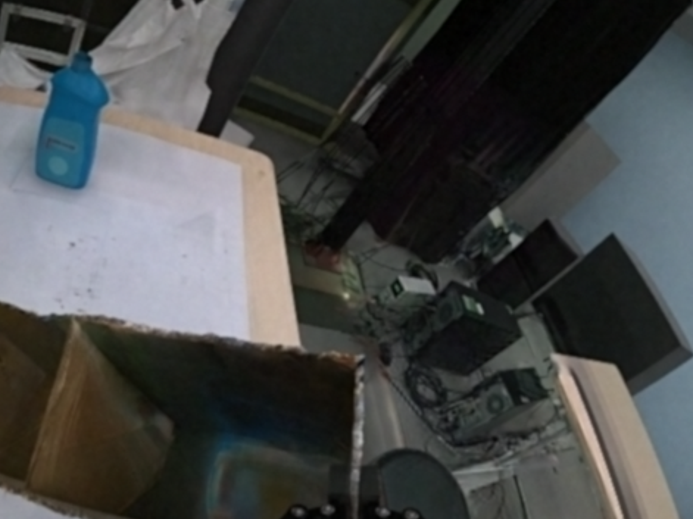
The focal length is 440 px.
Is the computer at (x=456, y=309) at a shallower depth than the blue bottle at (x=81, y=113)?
No
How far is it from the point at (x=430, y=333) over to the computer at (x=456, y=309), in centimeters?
15.8 cm
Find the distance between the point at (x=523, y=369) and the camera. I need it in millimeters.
1580 mm
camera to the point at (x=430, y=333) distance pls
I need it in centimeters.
169.7 cm
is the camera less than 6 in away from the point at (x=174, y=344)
No
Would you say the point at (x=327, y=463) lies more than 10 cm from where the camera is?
Yes
